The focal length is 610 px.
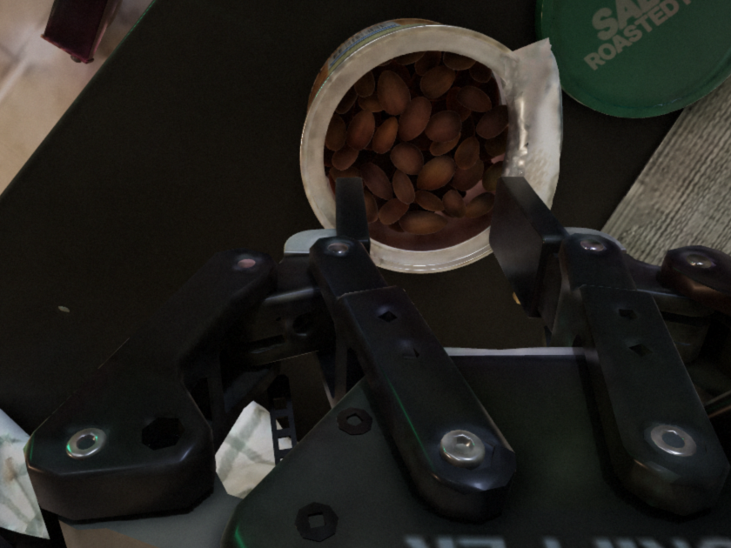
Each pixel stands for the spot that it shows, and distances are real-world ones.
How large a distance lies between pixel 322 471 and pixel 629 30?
0.754ft

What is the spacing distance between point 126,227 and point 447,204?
0.481ft

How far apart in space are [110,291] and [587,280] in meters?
0.236

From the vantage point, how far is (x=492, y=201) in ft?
0.769

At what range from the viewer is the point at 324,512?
74mm

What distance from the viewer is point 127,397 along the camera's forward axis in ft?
0.281

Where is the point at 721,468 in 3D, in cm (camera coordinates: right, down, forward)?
(4.1, 2.2, 7.5)

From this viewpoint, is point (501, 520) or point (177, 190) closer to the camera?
point (501, 520)

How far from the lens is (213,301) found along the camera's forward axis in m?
0.106

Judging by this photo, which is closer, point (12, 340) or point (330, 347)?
point (330, 347)

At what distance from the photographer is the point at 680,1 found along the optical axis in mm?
238

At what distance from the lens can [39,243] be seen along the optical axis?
0.273 m

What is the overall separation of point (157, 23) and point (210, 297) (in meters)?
0.175

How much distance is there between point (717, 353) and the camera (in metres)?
0.133

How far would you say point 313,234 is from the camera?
14.0cm

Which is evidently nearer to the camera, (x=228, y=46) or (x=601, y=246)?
(x=601, y=246)

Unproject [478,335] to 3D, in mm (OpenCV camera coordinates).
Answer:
(55, 30, 311)
